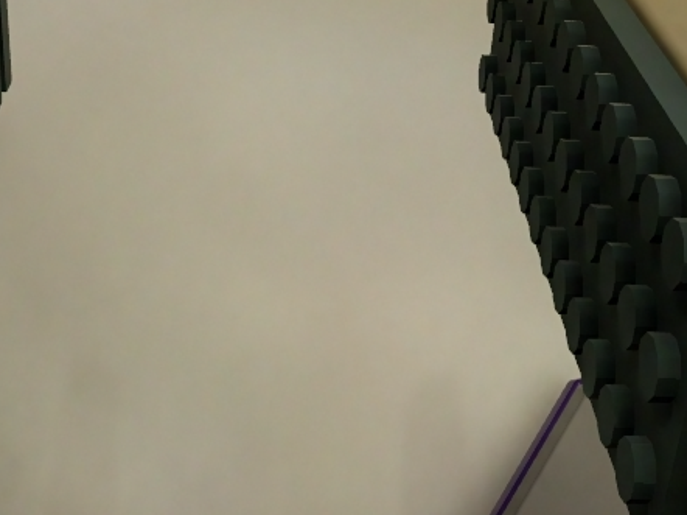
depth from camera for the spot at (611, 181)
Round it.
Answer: About 7 cm
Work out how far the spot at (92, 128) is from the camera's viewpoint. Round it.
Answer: About 19 cm
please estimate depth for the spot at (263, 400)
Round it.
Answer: About 19 cm
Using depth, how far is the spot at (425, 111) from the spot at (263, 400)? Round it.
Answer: About 5 cm
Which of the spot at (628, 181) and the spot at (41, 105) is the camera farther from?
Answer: The spot at (41, 105)
